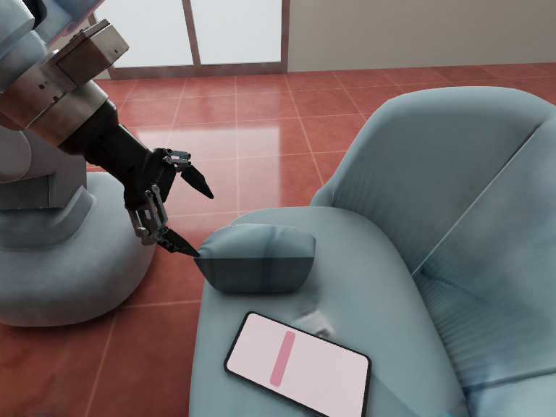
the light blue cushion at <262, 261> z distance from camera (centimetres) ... 38.3
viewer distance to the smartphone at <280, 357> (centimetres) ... 37.0
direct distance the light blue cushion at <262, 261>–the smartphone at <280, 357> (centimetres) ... 12.6
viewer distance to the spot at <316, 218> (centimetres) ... 56.2
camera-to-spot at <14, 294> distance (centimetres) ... 71.2
